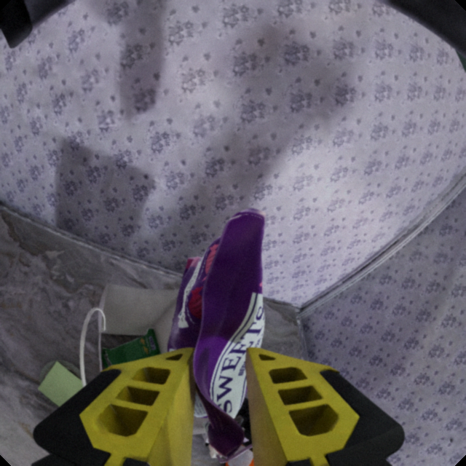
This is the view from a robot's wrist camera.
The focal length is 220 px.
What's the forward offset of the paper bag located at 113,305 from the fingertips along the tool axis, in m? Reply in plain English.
Along the tool axis, the paper bag located at 113,305 sits beyond the tool tip by 0.202m.
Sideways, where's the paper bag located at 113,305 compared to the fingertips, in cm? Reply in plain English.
With respect to the gripper tips, the lateral displacement of the paper bag located at 113,305 is 17.9cm left.
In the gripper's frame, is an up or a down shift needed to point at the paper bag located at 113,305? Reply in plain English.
In the tool frame, the vertical direction toward the paper bag located at 113,305 is down.
